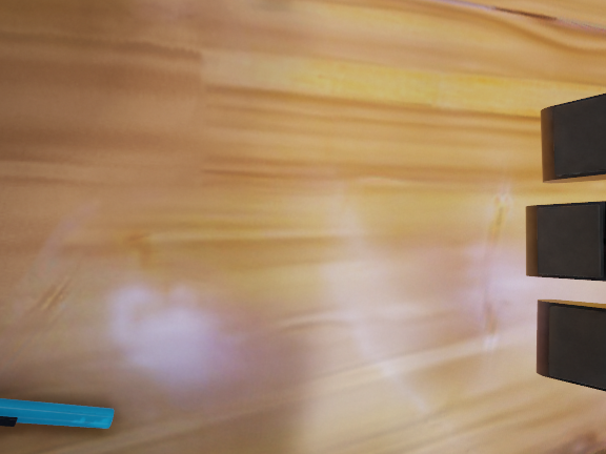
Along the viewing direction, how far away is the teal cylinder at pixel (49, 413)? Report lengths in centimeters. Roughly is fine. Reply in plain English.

From the lens, the teal cylinder at pixel (49, 413) is about 22 centimeters away.

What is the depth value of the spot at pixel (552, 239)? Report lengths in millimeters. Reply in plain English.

In this image, the depth of the spot at pixel (552, 239) is roughly 166 millimeters.

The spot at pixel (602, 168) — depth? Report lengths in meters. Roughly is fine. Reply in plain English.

Measured from the camera, the spot at pixel (602, 168) is 0.15 meters away.

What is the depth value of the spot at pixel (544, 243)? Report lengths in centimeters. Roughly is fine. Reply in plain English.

In camera coordinates, the spot at pixel (544, 243) has a depth of 17 centimeters.

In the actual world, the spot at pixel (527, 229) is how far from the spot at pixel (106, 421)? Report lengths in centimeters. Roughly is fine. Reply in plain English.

The vector from the spot at pixel (527, 229) to the spot at pixel (106, 421) has a length of 22 centimeters.

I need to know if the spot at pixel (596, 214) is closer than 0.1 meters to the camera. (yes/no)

no

